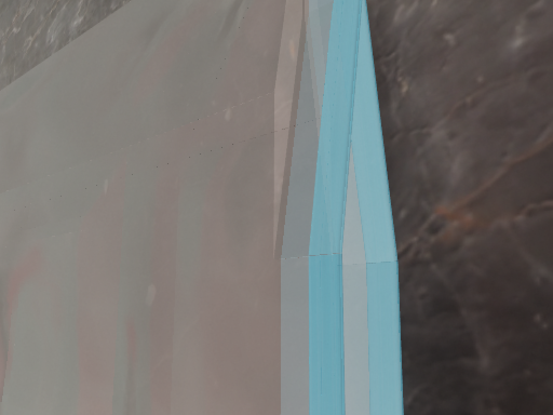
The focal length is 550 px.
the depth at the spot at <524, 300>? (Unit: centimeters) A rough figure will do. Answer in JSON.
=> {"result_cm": 11}
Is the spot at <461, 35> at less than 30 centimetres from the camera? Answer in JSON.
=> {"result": true}
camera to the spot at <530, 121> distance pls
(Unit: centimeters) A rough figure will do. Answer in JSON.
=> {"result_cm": 12}
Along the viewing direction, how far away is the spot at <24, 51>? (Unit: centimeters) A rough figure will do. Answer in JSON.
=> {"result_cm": 33}
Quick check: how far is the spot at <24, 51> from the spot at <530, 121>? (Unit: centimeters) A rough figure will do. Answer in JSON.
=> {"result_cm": 30}
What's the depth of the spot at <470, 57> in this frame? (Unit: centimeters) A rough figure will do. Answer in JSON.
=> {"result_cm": 13}
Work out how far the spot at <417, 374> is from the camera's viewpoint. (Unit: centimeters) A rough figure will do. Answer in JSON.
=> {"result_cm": 13}
